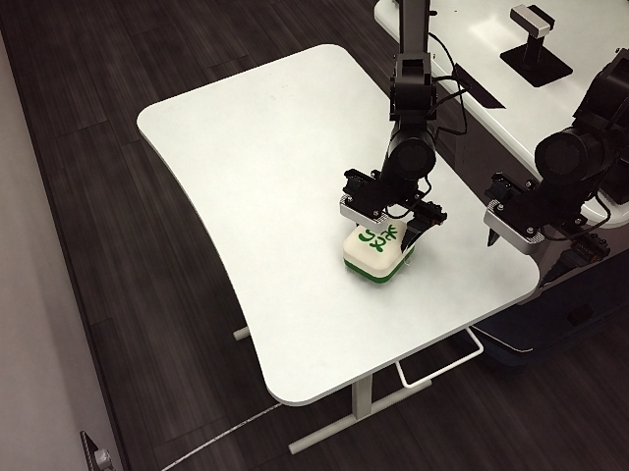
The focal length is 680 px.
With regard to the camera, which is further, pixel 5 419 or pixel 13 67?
pixel 13 67

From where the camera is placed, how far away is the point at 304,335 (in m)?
1.015

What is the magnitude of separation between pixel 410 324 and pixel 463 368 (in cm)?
73.6

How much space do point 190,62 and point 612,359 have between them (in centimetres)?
174.5

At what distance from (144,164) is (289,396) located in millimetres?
1420

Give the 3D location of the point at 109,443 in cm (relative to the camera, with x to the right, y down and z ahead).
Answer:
(-45.2, 45.8, 148.4)

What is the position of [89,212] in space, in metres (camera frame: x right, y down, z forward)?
(-0.694, -0.071, 2.078)

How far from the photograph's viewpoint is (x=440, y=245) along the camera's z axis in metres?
1.105

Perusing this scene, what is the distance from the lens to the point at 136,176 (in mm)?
2164

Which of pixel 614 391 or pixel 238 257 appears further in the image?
pixel 614 391

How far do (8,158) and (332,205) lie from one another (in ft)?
2.981

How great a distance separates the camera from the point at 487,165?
1.487 meters

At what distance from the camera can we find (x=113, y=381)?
1.717m

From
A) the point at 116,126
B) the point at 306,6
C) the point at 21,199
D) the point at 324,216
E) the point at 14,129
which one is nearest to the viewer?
the point at 324,216

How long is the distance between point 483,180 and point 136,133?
1262 millimetres

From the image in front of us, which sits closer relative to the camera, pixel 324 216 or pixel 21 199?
pixel 324 216

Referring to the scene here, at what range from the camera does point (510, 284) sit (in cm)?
105.2

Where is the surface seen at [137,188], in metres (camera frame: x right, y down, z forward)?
(-0.561, -0.148, 2.129)

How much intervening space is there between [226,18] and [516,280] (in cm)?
198.4

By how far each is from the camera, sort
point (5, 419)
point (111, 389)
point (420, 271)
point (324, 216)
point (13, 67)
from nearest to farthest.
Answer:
point (5, 419), point (420, 271), point (324, 216), point (111, 389), point (13, 67)

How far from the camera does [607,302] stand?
1.624 m

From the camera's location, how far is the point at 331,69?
1.400 metres

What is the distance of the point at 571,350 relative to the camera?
1.704 meters
